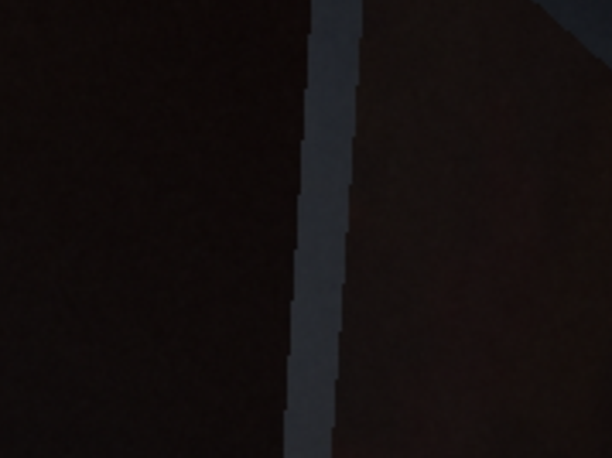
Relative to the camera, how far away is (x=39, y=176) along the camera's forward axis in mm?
1881

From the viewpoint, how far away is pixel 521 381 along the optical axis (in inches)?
58.22

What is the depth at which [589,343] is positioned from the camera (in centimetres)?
148.6

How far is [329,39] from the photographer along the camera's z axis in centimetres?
139.3

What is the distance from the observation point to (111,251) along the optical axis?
6.090 feet

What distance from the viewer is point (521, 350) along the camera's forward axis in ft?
4.831

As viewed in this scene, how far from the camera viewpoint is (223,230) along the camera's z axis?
186.6 centimetres
